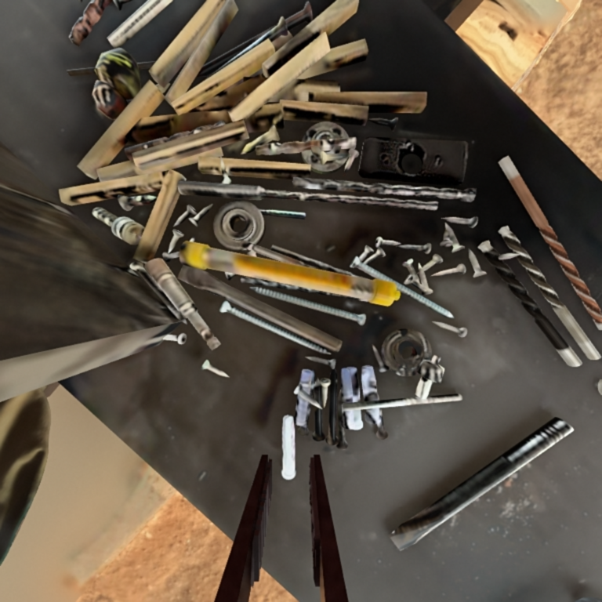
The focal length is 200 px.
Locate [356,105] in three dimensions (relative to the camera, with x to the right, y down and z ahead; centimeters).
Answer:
(3.4, -12.0, 12.5)

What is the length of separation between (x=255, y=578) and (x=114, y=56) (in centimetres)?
27.0

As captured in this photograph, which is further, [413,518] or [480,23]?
[480,23]

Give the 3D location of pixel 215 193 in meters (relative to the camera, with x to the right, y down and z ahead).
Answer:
(-0.053, -0.067, 0.127)

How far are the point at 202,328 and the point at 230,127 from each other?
0.400 feet

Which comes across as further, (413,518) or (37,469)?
(37,469)

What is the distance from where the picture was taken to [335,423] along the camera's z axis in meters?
0.135

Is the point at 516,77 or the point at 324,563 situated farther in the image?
the point at 516,77

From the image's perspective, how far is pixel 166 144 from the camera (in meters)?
0.121

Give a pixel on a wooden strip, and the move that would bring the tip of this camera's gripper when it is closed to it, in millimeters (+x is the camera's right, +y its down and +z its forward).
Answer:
(312, 112), offset (13, -223, -1)

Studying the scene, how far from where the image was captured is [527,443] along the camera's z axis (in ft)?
0.436

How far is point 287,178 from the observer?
0.426 ft

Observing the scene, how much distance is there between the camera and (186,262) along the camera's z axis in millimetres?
117

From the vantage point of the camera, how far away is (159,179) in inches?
5.00

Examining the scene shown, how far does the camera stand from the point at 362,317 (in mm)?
129

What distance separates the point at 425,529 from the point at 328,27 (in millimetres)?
320

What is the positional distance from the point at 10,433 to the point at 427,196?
0.505m

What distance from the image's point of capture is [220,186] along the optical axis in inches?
4.94
